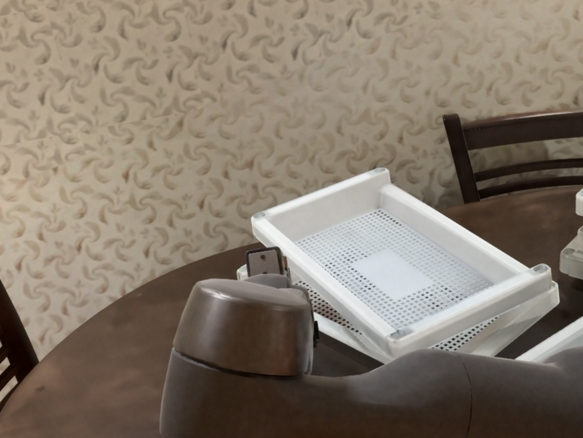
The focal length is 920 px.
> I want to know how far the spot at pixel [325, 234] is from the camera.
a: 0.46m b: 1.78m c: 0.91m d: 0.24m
b
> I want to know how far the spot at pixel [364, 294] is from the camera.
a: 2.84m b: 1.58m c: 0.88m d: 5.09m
b
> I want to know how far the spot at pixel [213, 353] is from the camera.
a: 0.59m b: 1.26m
a
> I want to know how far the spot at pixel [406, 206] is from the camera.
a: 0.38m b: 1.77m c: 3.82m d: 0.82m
b
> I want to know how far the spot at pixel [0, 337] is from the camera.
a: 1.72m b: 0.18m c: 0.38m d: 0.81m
a
